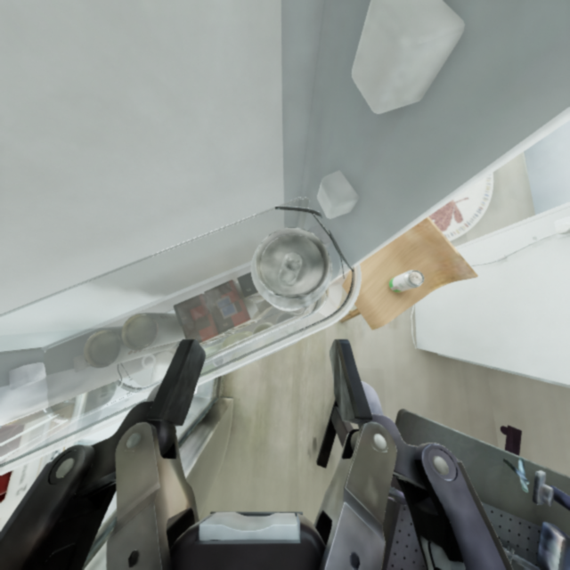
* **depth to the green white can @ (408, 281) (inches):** 24.8
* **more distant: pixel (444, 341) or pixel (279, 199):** pixel (444, 341)
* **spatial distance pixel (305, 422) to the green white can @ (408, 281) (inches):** 44.3
